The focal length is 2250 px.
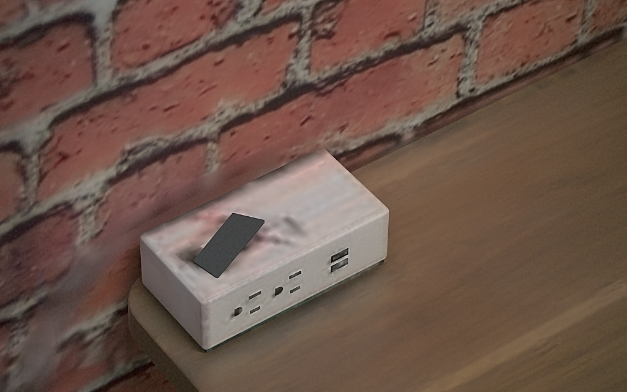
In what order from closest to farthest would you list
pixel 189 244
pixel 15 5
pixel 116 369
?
pixel 15 5 < pixel 189 244 < pixel 116 369

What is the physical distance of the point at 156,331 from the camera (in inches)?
53.89

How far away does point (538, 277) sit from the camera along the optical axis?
1.411m

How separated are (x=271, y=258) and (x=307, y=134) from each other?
0.119m

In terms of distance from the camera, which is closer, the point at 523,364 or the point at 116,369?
the point at 523,364

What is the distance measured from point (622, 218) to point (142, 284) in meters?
0.313

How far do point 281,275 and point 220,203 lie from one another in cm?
6.5

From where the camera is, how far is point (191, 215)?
1.376 meters

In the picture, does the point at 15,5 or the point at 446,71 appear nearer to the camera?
the point at 15,5

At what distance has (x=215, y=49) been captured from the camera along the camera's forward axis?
1333mm

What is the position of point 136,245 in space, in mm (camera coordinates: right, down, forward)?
(-110, 31, 1397)

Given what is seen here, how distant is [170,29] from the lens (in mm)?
1293

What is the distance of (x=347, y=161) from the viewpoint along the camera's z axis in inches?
58.24

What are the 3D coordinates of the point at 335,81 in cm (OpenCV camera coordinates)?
(1.4, -7.3, 142.2)

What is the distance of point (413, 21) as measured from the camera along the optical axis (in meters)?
1.429

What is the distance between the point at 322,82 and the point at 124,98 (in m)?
0.161

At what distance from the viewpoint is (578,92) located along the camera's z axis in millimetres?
1536
